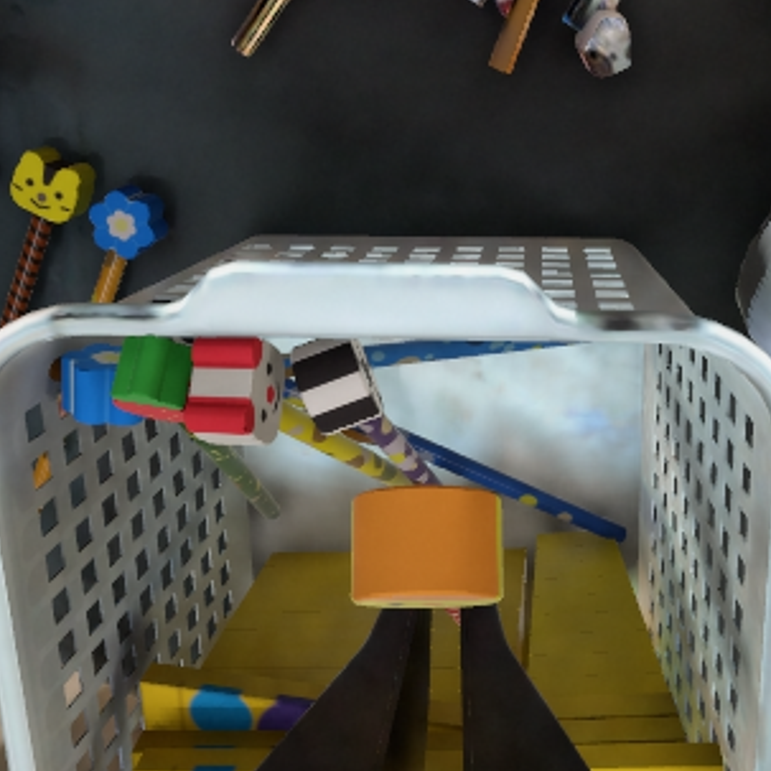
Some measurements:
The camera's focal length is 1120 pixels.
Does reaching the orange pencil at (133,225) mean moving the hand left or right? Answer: Pretty sure it's left.
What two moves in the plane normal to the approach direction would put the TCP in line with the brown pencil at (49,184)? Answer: Roughly 14.8 cm to the left and 1.2 cm up.
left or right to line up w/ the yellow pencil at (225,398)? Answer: Left, judging by the image.
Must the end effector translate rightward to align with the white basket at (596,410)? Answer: yes
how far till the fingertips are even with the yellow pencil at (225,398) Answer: About 5.3 cm along the axis.
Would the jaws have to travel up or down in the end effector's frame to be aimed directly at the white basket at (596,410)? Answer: In the gripper frame, pointing straight at the white basket at (596,410) requires the gripper to move down.
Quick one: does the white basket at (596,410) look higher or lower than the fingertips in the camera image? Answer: In the camera image, the white basket at (596,410) appears higher than the fingertips.
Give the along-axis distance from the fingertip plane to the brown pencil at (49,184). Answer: Roughly 21.6 cm.
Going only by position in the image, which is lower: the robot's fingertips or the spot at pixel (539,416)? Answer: The robot's fingertips are lower in the image.
